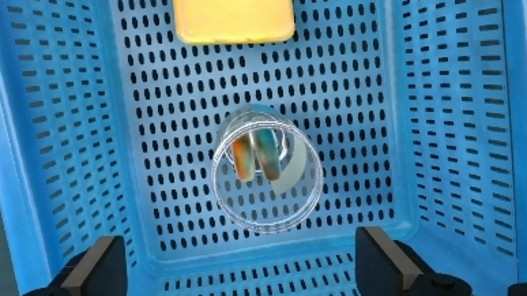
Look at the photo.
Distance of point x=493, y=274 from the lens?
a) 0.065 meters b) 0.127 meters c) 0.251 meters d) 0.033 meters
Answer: c
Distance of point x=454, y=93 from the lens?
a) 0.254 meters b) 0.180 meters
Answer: a
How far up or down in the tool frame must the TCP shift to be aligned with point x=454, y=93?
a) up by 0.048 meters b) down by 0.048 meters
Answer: a
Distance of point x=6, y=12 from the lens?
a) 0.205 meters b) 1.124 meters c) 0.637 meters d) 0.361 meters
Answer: a
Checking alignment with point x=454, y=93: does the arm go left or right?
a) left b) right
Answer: b
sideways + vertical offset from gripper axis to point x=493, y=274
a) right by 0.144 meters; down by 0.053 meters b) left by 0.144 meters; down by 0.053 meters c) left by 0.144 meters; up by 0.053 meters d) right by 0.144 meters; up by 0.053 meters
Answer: a
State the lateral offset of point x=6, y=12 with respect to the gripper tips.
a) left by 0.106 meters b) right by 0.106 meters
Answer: a
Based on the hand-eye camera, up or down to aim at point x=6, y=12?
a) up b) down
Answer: a
